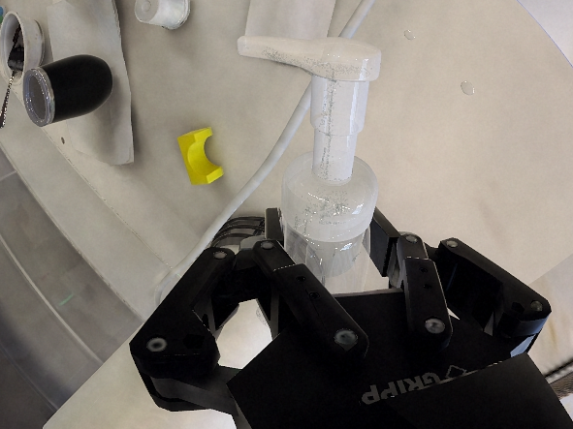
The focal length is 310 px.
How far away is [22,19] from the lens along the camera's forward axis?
0.33 meters

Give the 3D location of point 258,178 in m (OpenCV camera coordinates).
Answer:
(-0.023, -0.029, 0.250)

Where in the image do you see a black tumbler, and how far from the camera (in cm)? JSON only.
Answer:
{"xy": [80, 89], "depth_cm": 30.9}

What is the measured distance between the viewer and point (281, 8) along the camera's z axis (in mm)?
250

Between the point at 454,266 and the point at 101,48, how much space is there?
47.8 cm

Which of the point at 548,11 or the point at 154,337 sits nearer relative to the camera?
the point at 154,337

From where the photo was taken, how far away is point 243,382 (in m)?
0.07

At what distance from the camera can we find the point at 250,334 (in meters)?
0.28

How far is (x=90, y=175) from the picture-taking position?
1.646ft

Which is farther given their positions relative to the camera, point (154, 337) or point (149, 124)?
point (149, 124)

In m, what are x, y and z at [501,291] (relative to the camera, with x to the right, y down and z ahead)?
(0.078, 0.027, 0.092)

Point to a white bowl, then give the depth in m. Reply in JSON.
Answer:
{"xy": [36, 38], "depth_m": 0.362}

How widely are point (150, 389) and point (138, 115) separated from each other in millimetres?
401

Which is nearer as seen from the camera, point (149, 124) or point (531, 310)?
point (531, 310)

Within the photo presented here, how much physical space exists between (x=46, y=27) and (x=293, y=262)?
62.6cm

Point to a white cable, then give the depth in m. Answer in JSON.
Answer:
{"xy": [234, 203], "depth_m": 0.261}

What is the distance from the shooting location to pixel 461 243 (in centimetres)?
12.3

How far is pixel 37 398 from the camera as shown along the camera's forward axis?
274 millimetres

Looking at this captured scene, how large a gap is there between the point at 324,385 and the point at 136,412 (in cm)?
19.1

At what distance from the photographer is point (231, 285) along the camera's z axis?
0.12 m

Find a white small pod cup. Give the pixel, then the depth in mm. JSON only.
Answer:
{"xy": [164, 11], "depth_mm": 255}
